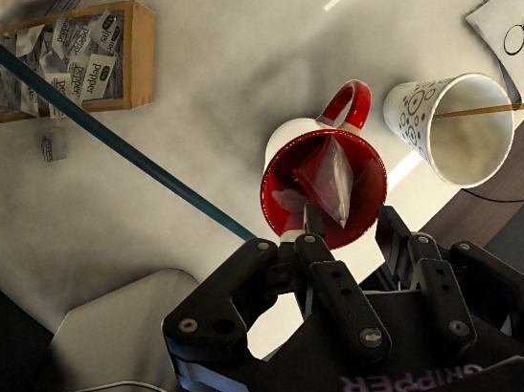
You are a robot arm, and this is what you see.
In the gripper's own frame, what's the up/down move from the current aim to the crumpled packet seen at [322, 172], in cm? Use signs: + is up.
0.2
What translation, sideways and vertical only, points the jaws at the surface at [132, 123], in cm? Count right and up as positive.
-18.7, 3.9
Sideways, where's the crumpled packet seen at [322, 172] compared to the fingertips, in cm? Positive means right.
-0.5
Before grasping the surface at [489, 116], what lateral and vertical alignment move is needed, in cm? Positive means right and up.
14.1, 5.4
From the tips of the fingers, how far forward along the approach axis is the surface at [132, 123], in cm?
13.9
Project the fingertip-to-crumpled packet seen at [322, 172] vector onto the approach axis: how long is it, in cm?
8.0
